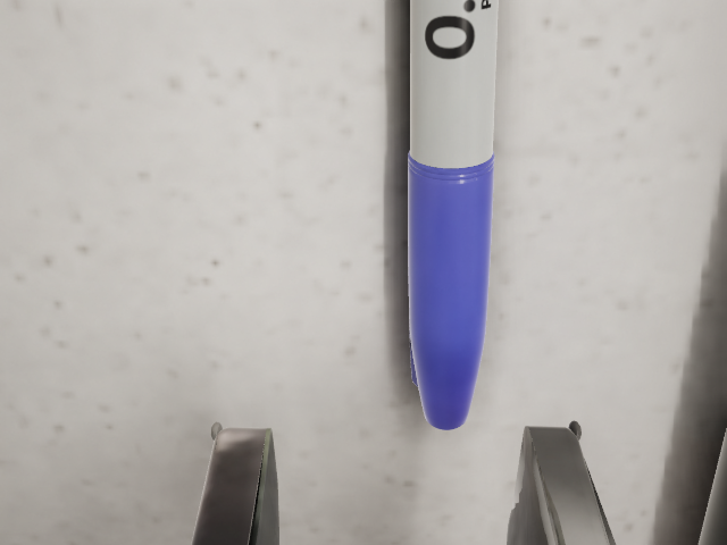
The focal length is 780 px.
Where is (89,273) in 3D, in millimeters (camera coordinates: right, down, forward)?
(-46, 0, 132)

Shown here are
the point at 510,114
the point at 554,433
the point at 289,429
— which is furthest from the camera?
the point at 289,429

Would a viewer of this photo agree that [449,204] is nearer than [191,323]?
Yes

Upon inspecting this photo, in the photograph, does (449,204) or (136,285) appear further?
(136,285)

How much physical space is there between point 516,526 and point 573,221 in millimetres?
50

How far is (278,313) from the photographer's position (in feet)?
0.450

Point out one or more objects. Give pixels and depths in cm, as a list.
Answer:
- marker [452, 49]: 10.1 cm

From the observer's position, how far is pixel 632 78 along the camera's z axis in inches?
4.55

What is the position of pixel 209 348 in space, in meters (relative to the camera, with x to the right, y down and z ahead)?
(-0.028, 0.014, 0.141)

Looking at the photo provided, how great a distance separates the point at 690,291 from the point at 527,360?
0.030m

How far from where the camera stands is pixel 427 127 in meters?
0.107

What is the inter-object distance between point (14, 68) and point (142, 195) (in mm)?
26

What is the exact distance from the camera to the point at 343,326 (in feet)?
0.455

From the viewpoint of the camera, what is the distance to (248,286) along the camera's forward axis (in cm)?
13.4

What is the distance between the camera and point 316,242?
0.425 feet

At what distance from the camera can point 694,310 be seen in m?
0.138

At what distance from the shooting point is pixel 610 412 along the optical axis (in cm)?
15.0
